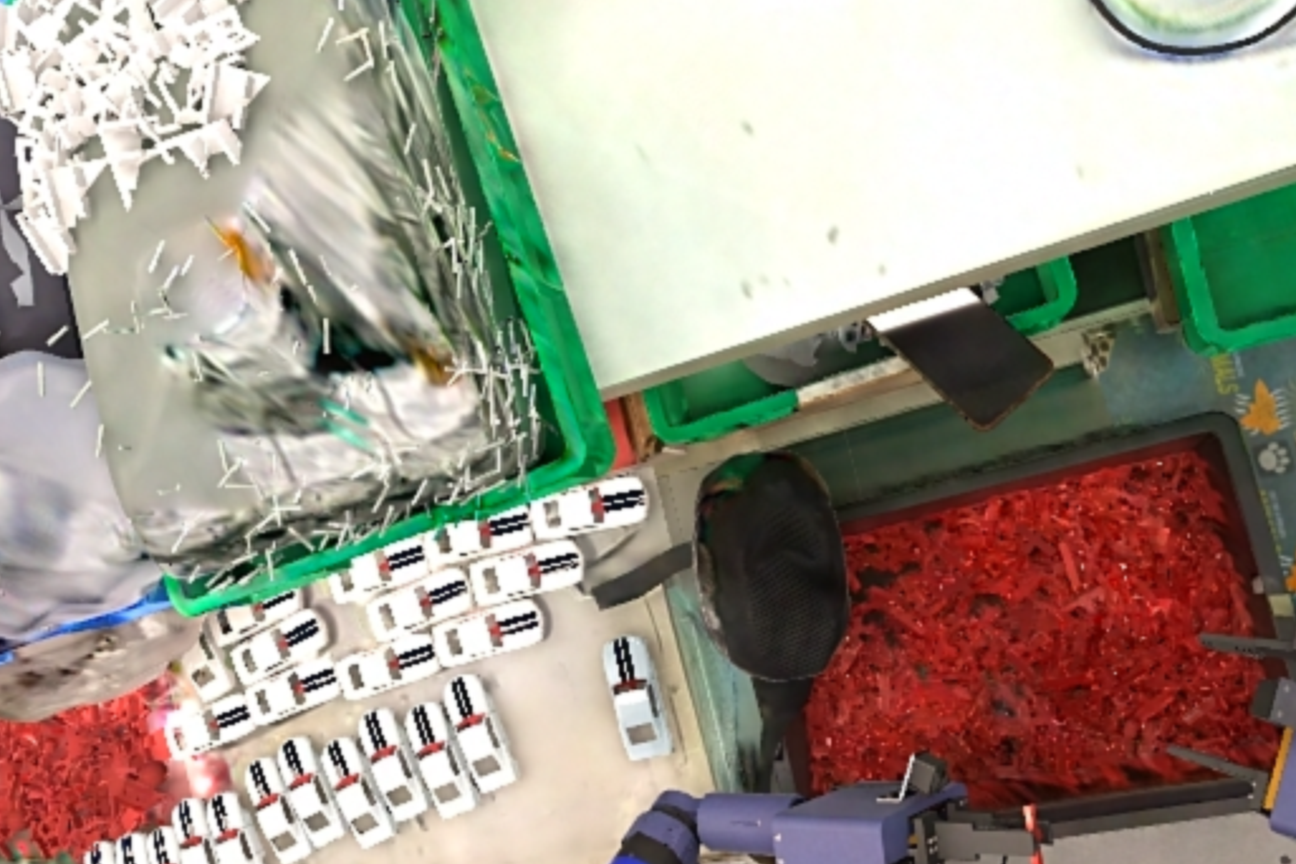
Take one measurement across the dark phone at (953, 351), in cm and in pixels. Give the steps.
Real size ≈ 7.8 cm
Edges: (926, 381), (995, 308)
Apparent size = √((995 - 926)² + (381 - 308)²) = 100 px
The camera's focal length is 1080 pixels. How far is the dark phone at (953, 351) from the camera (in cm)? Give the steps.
Depth = focal length · real size / apparent size = 1080 · 7.8 / 100 = 84.2 cm
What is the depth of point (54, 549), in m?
0.80
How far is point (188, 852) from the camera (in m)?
1.34
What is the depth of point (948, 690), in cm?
104.2
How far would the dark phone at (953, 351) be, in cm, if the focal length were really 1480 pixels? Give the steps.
Depth = focal length · real size / apparent size = 1480 · 7.8 / 100 = 115.4 cm
